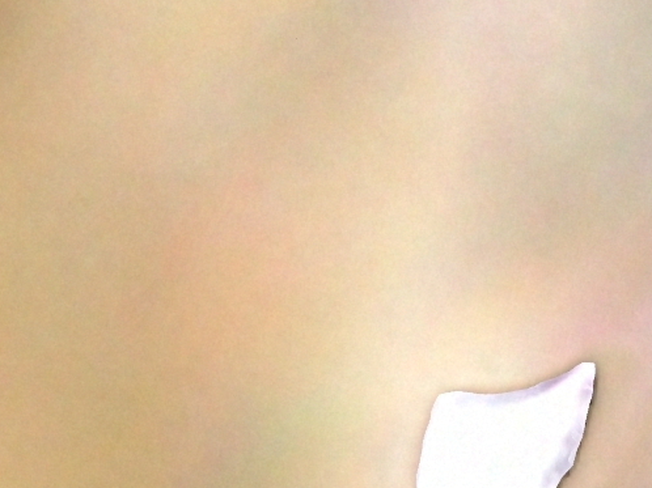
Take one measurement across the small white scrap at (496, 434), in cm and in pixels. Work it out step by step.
Actual size ≈ 9.3 cm
Opposite edges: (430, 418), (575, 454)
Apparent size = sqrt((575 - 430)^2 + (454 - 418)^2) = 149 px
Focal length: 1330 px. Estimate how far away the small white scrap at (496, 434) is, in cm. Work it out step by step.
Distance from the camera = focal length * actual size / apparent size = 1330 * 9.3 / 149 = 83.0 cm
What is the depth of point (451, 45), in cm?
95.0
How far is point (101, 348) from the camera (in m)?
0.857
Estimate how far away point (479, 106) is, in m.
0.929
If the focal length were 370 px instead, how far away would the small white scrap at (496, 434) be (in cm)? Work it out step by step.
Distance from the camera = focal length * actual size / apparent size = 370 * 9.3 / 149 = 23.1 cm
